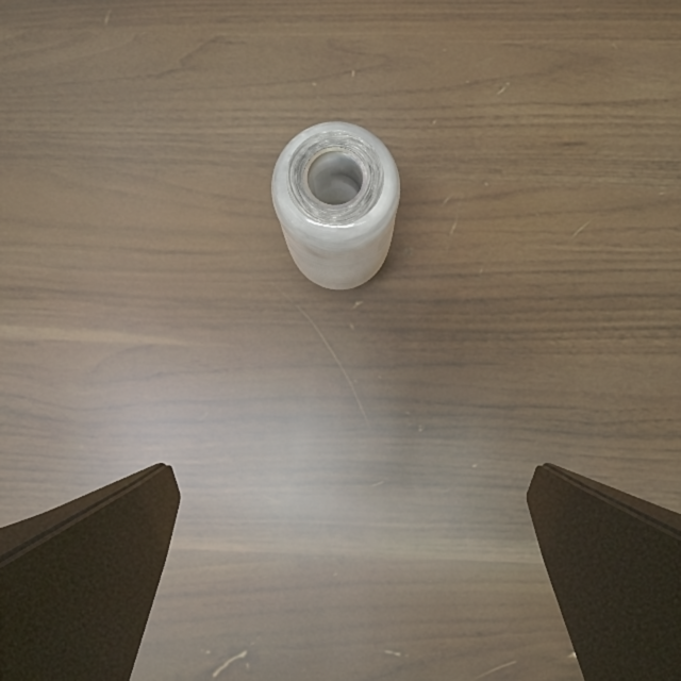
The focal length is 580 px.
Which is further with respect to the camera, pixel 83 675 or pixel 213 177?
pixel 213 177

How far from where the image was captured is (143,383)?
1.014 feet

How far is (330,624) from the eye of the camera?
11.68 inches

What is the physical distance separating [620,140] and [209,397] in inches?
10.35

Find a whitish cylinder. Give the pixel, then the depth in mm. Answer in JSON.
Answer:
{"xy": [311, 182], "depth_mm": 225}

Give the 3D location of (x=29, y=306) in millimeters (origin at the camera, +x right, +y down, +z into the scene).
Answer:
(-168, -18, 314)

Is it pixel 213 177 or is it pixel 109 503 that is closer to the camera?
pixel 109 503

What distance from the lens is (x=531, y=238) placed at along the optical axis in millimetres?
313

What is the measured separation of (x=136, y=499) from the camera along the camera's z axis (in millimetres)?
96

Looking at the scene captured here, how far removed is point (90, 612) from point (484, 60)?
330mm

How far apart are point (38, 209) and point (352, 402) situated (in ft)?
0.663

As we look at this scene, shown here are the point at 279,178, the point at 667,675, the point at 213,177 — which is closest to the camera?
the point at 667,675

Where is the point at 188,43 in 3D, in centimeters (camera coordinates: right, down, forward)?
(-8.5, -16.7, 32.6)

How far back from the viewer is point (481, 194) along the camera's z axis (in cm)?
31.5

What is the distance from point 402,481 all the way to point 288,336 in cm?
9.7

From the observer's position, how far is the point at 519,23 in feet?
1.061

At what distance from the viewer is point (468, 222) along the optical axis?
314mm

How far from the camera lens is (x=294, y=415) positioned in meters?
0.306
